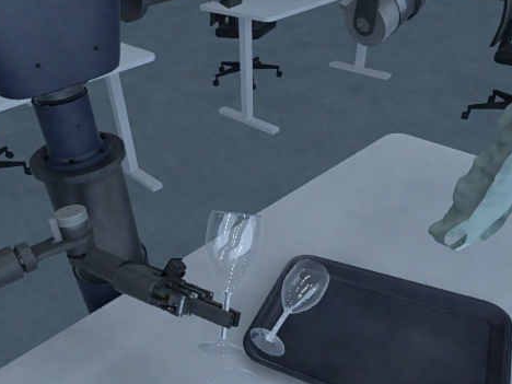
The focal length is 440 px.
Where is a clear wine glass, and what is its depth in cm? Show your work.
Location: (233, 255)
Endpoints: (207, 259), (254, 264)
Span in pixels = √((254 - 207)² + (264 - 259)²) = 47 px
Actual span ≈ 6.3 cm
Depth = focal length × actual span / span in pixels = 440 × 6.3 / 47 = 59.0 cm
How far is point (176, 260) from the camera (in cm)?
66.7
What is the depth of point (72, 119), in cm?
76.4
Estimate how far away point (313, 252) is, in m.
0.982
